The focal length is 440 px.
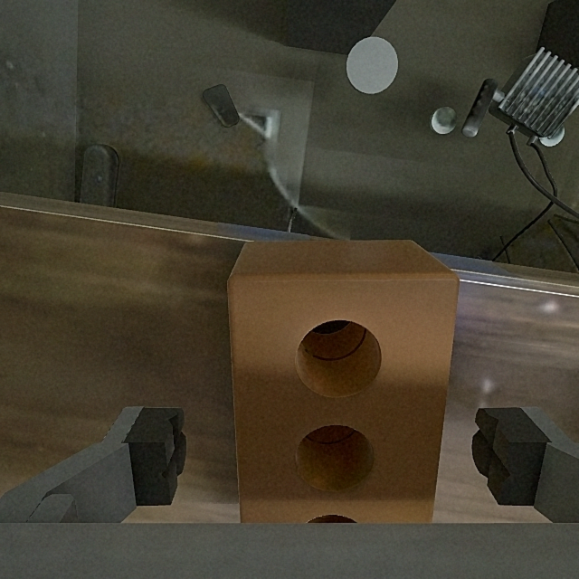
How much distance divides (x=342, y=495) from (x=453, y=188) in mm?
972

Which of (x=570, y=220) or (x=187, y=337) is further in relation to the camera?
(x=570, y=220)

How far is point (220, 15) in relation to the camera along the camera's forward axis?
34.53 inches

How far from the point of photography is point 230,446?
158 millimetres

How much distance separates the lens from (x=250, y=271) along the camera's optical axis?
10.1 cm

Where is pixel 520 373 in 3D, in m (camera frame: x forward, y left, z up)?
(0.149, -0.078, -0.028)

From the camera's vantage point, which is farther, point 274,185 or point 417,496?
point 274,185

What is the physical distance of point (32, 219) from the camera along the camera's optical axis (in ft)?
0.437

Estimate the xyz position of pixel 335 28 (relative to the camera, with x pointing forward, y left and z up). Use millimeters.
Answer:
(720, -75, 426)

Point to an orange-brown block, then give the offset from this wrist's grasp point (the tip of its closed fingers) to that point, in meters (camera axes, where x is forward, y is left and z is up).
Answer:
[361, 435], offset (0.008, -0.010, -0.005)

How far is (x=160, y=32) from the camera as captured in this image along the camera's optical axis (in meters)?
0.886

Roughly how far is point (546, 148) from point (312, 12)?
0.613m

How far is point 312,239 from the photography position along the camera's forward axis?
0.502ft

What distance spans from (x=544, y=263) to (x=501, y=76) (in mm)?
429

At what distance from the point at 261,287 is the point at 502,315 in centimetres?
8.7

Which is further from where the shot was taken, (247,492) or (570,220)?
(570,220)

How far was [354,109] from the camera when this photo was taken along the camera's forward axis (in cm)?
93.0

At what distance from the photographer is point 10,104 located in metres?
0.717
